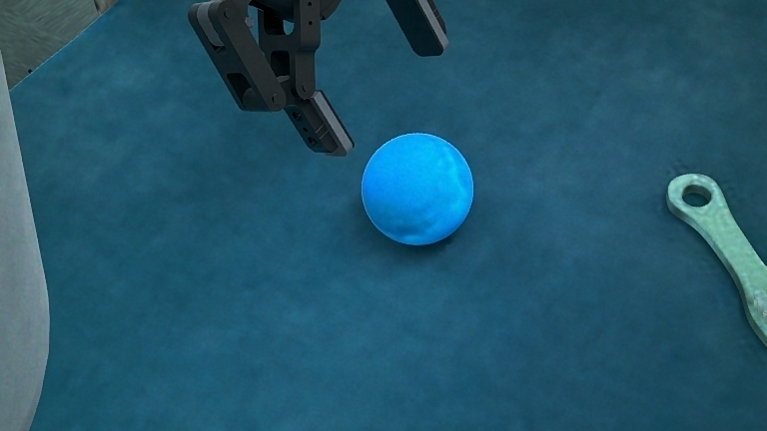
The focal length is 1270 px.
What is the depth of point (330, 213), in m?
0.752
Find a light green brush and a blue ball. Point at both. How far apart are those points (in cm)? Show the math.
Light green brush: at (726, 228), depth ≈ 71.4 cm
Blue ball: at (425, 169), depth ≈ 68.8 cm
Difference across the image ≈ 17.4 cm
Depth difference = 71.4 - 68.8 = 2.6 cm
Total distance = √(difference across the image² + depth difference²) = √(17.4² + 2.6²) = 17.6 cm
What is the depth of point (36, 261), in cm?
14.7
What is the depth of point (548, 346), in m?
0.684
